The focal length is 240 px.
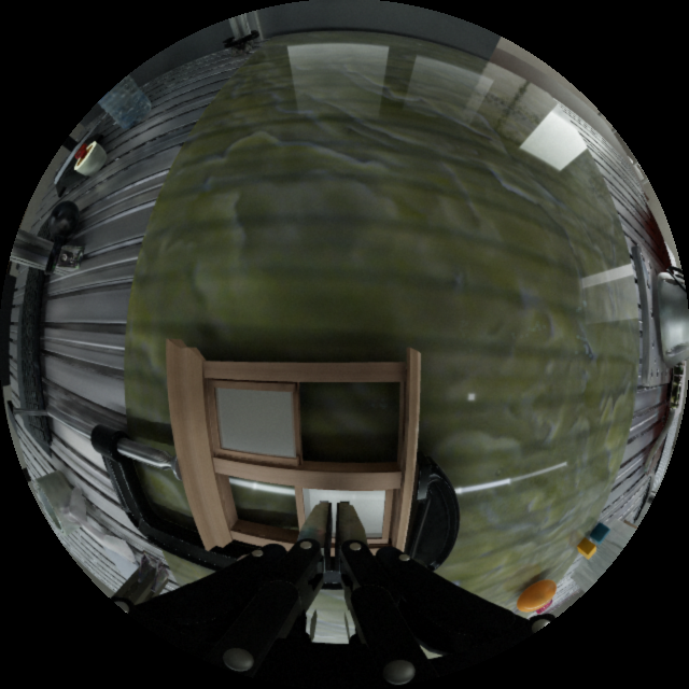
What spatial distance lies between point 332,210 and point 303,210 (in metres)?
0.020

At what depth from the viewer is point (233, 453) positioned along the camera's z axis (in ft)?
0.413

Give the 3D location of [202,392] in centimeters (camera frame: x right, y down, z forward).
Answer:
(-8.4, 2.8, 12.2)

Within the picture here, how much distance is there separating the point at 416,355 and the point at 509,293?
4.04 inches

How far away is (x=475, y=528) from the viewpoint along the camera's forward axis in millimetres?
140

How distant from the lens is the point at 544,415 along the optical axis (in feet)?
0.467

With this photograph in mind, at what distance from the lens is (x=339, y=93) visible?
0.485 feet

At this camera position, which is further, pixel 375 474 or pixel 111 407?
pixel 111 407

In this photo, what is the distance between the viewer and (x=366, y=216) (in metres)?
0.144

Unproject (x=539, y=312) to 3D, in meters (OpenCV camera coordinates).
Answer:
(0.155, -0.025, 0.144)

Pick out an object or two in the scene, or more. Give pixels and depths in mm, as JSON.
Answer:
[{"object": "wooden sliding window", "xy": [261, 441], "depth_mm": 127}]

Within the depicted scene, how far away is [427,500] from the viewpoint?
113 mm

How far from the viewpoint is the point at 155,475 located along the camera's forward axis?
0.454 ft

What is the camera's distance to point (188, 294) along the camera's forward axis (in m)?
0.142

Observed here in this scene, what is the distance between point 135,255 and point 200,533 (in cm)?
23.2

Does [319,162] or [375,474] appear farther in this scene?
[319,162]

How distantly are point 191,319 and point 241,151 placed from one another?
0.151m
